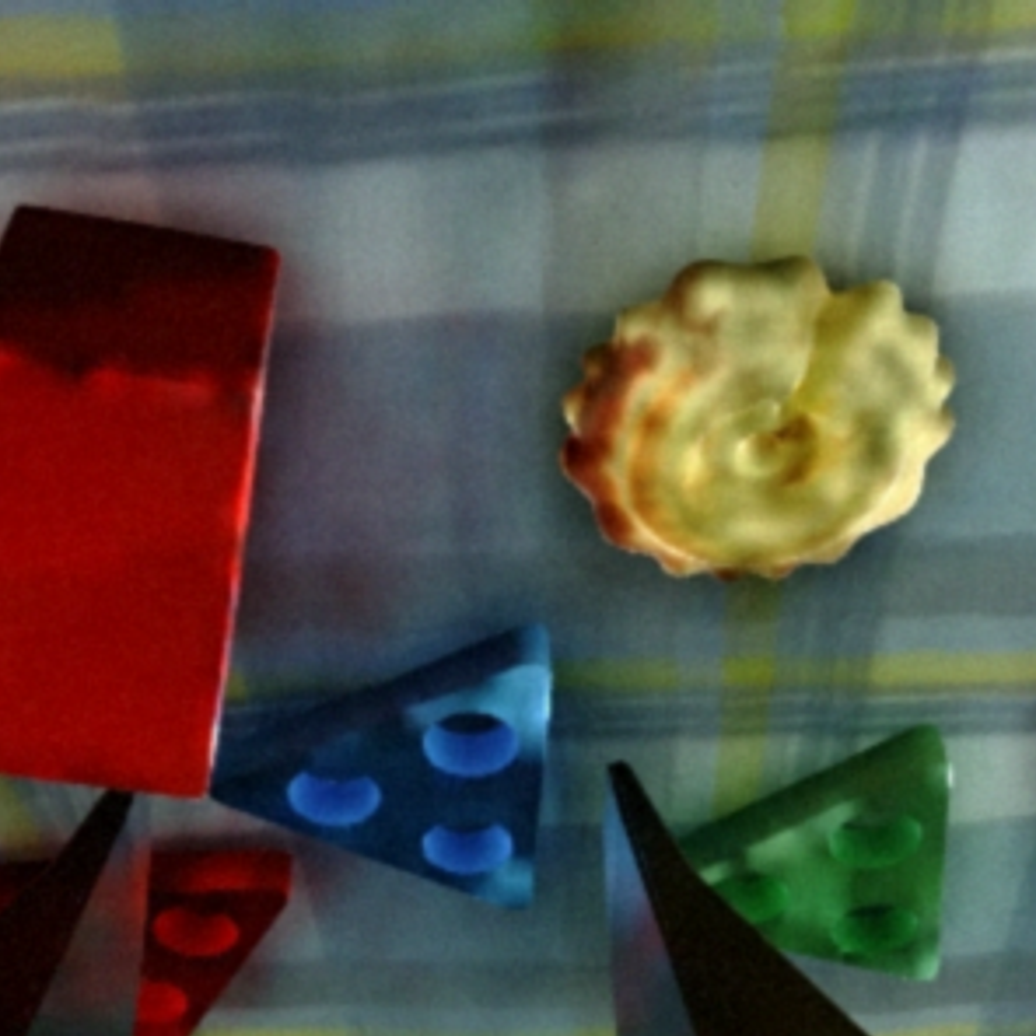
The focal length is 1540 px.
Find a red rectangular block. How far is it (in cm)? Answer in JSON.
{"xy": [117, 498], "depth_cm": 15.2}
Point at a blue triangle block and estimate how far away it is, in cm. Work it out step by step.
Pixel: (435, 785)
Opposite edges: (231, 742), (541, 767)
Size in pixels = √((541 − 231)² + (767 − 742)²) = 311 px
Actual size ≈ 4.4 cm
Depth = focal length × actual size / size in pixels = 1540 × 4.4 / 311 = 21.8 cm
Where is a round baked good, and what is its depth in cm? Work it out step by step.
Pixel: (785, 397)
Opposite edges: (570, 420), (954, 420)
Size in pixels = 954 − 570 = 384 px
Actual size ≈ 4.3 cm
Depth = focal length × actual size / size in pixels = 1540 × 4.3 / 384 = 17.2 cm
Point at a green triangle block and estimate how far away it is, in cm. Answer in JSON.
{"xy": [908, 876], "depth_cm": 22.4}
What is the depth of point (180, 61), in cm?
15.0
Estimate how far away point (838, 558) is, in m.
0.186
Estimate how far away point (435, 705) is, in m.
0.201
